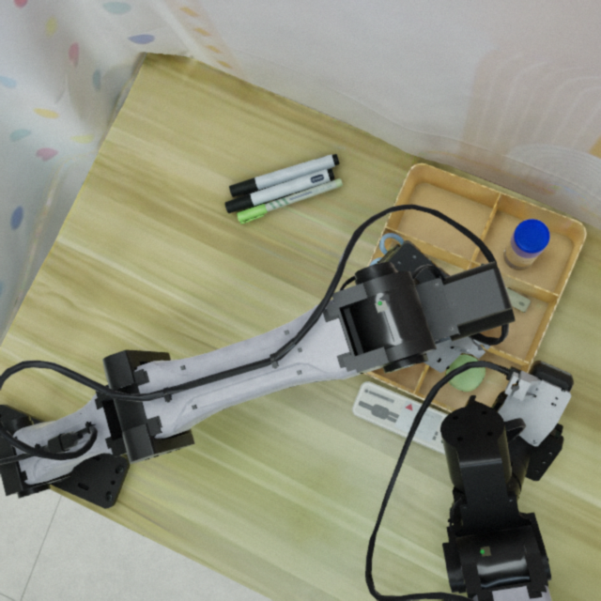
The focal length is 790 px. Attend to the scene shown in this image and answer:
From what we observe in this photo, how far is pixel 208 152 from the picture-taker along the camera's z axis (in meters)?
1.052

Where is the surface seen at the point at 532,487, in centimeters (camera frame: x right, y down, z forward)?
(27.6, 22.3, 94.1)

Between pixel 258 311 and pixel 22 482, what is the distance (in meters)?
0.346

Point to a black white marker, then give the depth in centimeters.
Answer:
(297, 170), 101.1 centimeters

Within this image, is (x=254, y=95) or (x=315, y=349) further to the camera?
(x=254, y=95)

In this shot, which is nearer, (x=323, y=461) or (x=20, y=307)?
(x=323, y=461)

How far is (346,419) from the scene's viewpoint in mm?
986

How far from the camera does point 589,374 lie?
944mm

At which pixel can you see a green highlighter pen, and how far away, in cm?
[297, 197], 101.4 cm

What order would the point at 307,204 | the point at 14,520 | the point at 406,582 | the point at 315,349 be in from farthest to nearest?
the point at 14,520, the point at 307,204, the point at 406,582, the point at 315,349

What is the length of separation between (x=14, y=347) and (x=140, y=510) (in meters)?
0.279

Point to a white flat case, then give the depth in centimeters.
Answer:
(394, 406), 96.0 centimeters

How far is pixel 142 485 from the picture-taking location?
1.021 metres

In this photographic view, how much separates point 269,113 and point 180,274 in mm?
243

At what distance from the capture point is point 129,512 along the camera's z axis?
1021 millimetres

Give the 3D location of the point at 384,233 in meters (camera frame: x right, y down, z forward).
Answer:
(0.098, -0.079, 0.928)

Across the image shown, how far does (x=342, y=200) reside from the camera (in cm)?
101.5

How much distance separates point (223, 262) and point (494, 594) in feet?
1.796

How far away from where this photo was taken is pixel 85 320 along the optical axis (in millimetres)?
1057

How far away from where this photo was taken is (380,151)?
1013 millimetres
